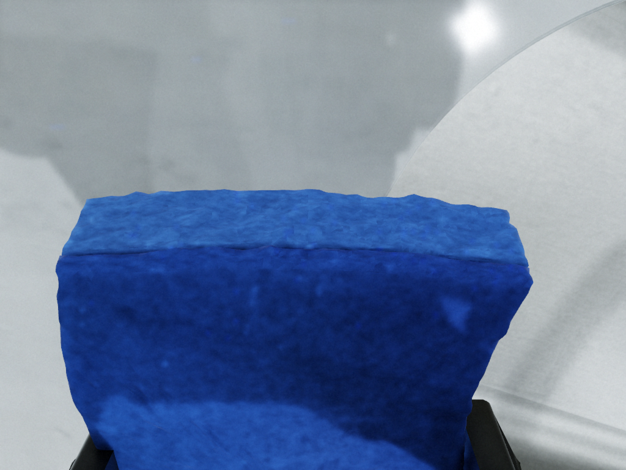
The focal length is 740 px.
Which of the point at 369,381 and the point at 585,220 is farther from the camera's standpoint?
the point at 585,220

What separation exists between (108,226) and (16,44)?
7.8 cm

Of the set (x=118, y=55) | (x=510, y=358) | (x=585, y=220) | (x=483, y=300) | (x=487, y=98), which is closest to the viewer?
(x=483, y=300)

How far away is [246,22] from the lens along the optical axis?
17.3 cm

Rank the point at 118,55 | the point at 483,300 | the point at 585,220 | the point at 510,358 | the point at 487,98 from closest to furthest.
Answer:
the point at 483,300 < the point at 118,55 < the point at 487,98 < the point at 585,220 < the point at 510,358

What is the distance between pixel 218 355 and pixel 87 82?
0.092 m

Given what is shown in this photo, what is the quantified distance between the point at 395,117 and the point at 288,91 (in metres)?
0.028

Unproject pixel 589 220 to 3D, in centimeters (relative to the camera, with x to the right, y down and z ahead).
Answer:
(18.7, -1.0, 50.0)

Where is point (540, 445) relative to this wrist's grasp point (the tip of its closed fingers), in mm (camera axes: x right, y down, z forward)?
(188, 130, 436)

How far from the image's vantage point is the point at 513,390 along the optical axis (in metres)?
0.581

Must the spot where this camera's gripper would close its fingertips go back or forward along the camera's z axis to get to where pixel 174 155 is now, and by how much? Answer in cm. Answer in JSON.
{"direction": "forward", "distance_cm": 2.9}

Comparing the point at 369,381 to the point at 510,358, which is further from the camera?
the point at 510,358

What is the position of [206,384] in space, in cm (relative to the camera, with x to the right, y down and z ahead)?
(-1.8, 2.5, 12.5)

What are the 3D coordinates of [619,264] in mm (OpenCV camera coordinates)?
(218, 21, 525)

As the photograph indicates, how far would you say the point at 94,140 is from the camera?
19.0 centimetres

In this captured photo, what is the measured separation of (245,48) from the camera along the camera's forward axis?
0.176 meters

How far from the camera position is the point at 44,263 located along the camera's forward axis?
0.213 m

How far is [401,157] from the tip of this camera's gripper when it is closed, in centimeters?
7.3

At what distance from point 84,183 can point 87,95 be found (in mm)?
26

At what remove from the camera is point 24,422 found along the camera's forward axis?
0.827 feet

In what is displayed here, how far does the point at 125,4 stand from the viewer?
0.170 meters

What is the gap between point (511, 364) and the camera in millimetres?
568

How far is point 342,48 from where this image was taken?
0.578 ft

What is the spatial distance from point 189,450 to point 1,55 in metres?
0.107

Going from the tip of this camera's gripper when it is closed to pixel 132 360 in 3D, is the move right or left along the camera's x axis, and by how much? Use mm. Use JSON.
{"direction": "left", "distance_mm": 26}

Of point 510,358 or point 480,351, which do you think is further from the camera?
point 510,358
